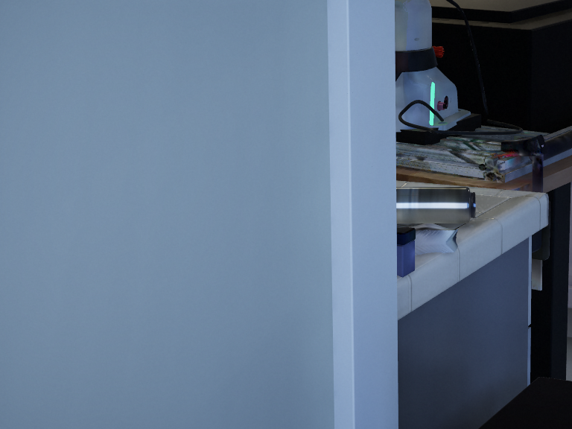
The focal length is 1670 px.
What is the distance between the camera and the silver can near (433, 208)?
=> 2.3 meters
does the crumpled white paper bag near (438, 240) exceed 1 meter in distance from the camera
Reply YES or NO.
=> YES
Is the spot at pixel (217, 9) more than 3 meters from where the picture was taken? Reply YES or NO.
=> NO
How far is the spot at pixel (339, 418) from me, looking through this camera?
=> 1.9 meters
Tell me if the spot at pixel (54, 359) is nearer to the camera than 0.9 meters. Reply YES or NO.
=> NO
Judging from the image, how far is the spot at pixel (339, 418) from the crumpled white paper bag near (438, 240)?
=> 0.4 meters
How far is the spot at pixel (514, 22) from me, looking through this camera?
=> 3.1 meters
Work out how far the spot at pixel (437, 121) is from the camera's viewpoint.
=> 3.0 meters
